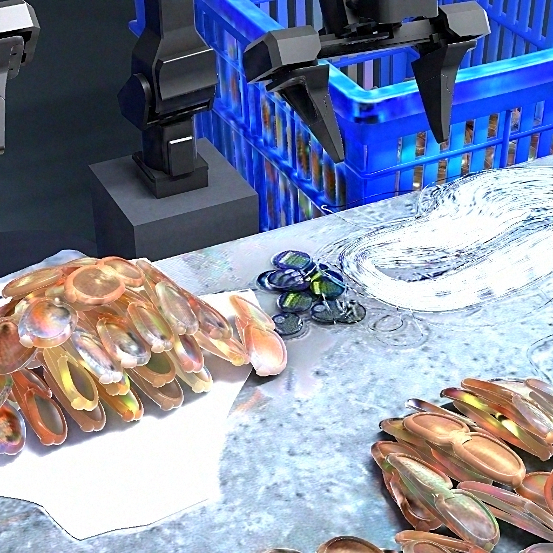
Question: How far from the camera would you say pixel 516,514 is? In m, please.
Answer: 1.00 meters

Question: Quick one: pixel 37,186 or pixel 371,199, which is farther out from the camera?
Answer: pixel 37,186

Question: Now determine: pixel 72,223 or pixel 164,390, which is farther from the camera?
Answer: pixel 72,223

